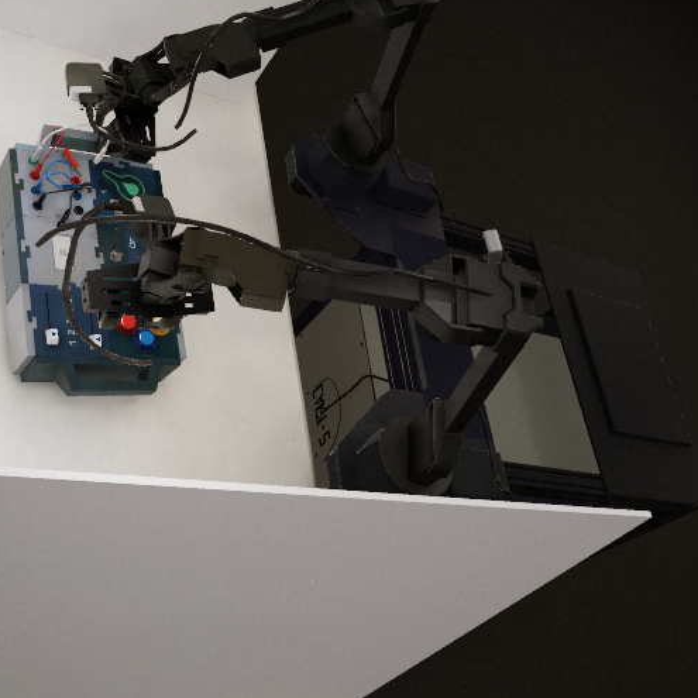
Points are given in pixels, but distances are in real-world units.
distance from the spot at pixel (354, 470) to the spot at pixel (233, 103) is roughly 80.8 cm
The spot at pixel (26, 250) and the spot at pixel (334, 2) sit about 52.6 cm from each other.
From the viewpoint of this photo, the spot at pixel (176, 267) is 92.6 cm away.
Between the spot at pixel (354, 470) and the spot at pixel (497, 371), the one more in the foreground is the spot at pixel (497, 371).
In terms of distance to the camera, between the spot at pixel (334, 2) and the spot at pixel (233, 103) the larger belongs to the spot at pixel (233, 103).
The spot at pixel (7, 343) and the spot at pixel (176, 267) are 38.6 cm apart.
